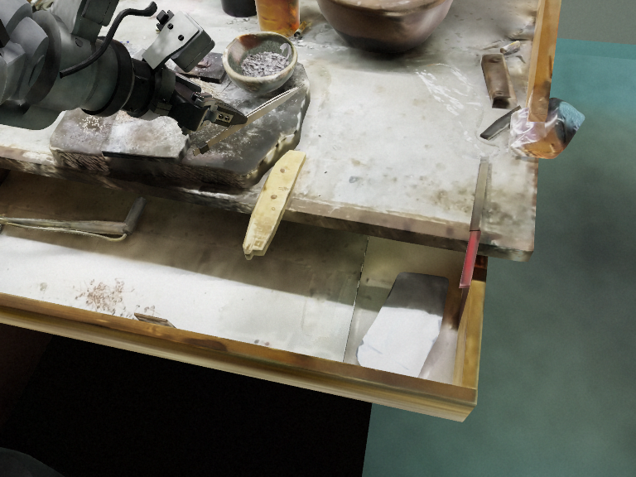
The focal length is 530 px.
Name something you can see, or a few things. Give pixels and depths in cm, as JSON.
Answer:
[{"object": "red handled file", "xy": [472, 256], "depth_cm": 58.7}, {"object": "dark brown metal block", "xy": [499, 90], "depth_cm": 72.0}, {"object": "steel tweezers", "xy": [266, 107], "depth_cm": 65.0}, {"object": "wooden strip", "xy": [264, 231], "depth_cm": 61.6}, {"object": "clear plastic bag", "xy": [544, 146], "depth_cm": 65.4}, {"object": "clear plastic sheet", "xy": [438, 81], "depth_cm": 75.1}]

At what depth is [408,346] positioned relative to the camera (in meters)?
0.65

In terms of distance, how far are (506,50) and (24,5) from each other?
65.0 centimetres

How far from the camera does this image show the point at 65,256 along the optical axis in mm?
758

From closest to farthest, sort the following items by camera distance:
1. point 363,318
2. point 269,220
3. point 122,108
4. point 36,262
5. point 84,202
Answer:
point 122,108 → point 269,220 → point 363,318 → point 36,262 → point 84,202

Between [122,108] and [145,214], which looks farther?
[145,214]

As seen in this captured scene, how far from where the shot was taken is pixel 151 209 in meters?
0.79

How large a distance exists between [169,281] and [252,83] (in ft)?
0.94

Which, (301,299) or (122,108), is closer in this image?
(122,108)

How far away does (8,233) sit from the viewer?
783 millimetres

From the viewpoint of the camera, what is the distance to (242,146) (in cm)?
66.3

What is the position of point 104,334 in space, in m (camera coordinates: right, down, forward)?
(-0.257, 0.115, 0.645)

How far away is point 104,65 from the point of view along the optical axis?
0.45m

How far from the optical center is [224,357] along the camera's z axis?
61.4 centimetres

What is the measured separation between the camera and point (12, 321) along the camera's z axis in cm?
69.5

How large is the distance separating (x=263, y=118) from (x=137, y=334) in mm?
309

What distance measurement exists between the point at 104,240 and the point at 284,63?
1.173 feet

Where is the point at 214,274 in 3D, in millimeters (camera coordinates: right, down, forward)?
(-141, 49, 732)
